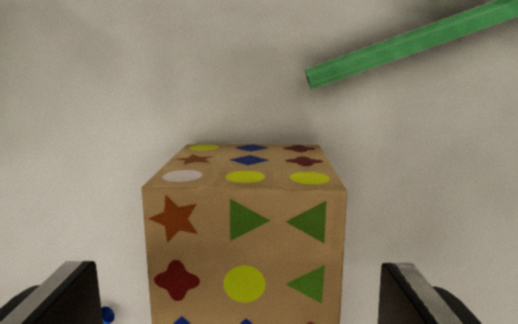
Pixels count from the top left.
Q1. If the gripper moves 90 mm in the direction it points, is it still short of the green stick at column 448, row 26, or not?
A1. No.

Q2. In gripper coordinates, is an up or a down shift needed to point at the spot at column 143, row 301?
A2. Down.

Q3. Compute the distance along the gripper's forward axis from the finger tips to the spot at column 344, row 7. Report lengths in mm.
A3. 49 mm.

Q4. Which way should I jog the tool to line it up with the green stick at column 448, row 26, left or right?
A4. Right.

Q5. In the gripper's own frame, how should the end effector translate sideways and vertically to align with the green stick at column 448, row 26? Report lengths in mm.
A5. 70 mm right and 72 mm up.

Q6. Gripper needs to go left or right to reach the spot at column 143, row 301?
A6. Left.

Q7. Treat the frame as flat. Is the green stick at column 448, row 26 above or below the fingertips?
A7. Above.

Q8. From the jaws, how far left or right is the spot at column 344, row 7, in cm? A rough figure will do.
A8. 4 cm right.

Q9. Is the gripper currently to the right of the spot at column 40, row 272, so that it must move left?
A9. Yes.

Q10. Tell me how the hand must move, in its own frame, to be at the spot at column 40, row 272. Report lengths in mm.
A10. 91 mm left, 29 mm down and 53 mm forward.

